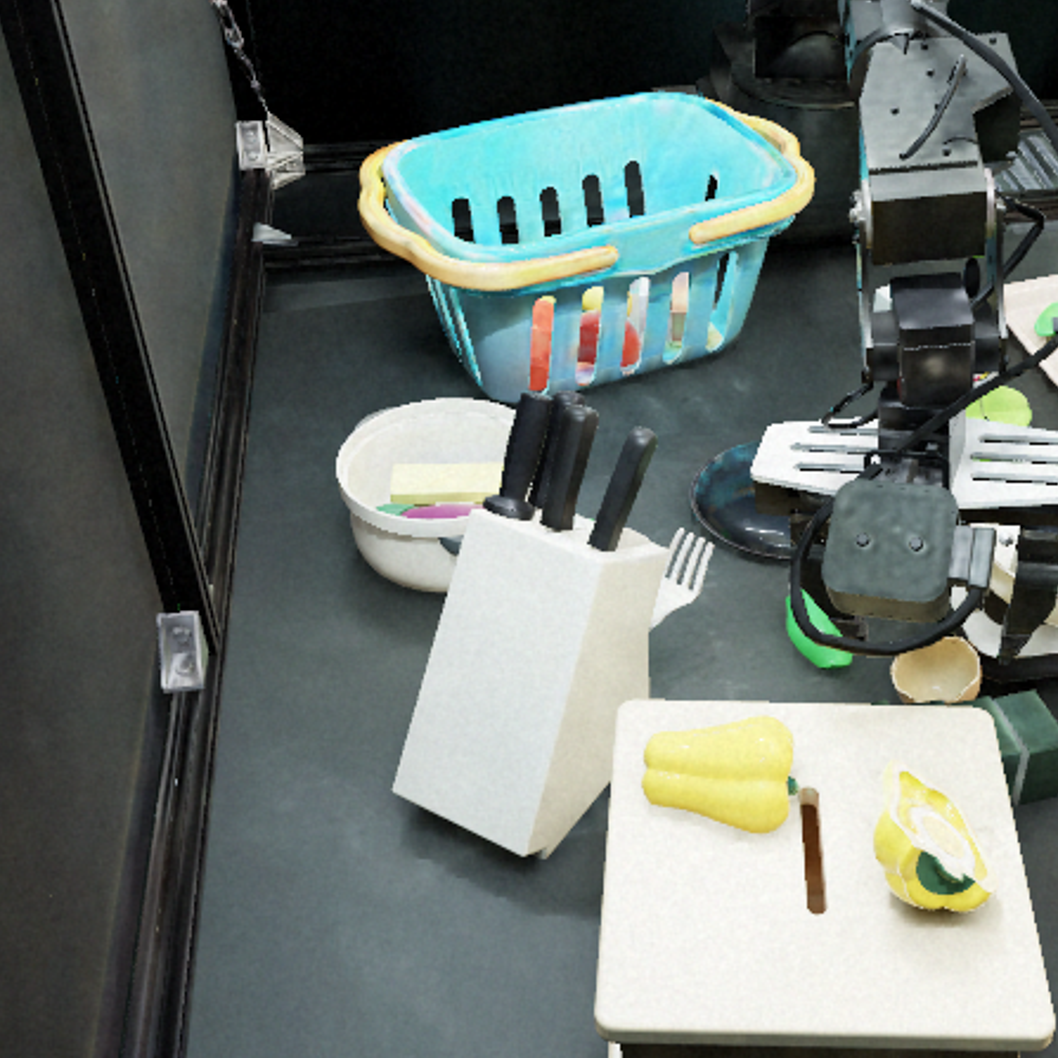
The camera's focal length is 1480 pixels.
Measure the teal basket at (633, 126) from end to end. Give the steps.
True span: about 24.7 cm
Edges: (426, 280), (814, 190)
Apparent span = sqrt((814 - 426)^2 + (280 - 190)^2) = 398 px
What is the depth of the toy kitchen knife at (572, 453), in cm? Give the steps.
True span: about 5.6 cm
Edges: (555, 532), (583, 407)
Apparent span = sqrt((583 - 555)^2 + (532 - 407)^2) = 128 px
Depth = focal length * true span / apparent span = 1480 * 5.6 / 128 = 64.8 cm
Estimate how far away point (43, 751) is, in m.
0.53
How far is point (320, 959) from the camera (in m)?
0.63
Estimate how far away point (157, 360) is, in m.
0.80
